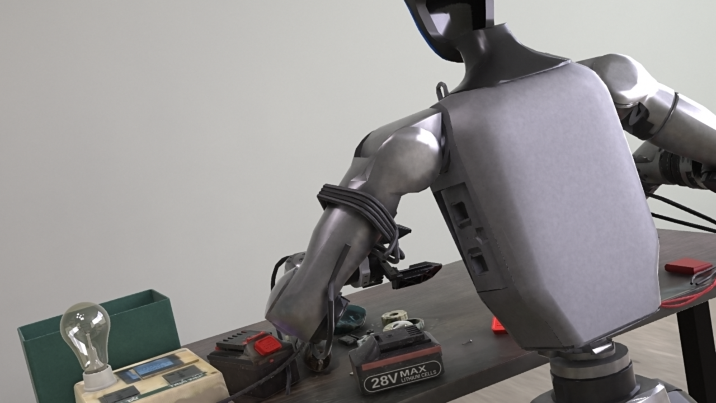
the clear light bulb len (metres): 0.09
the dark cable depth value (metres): 0.97
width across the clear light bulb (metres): 0.05
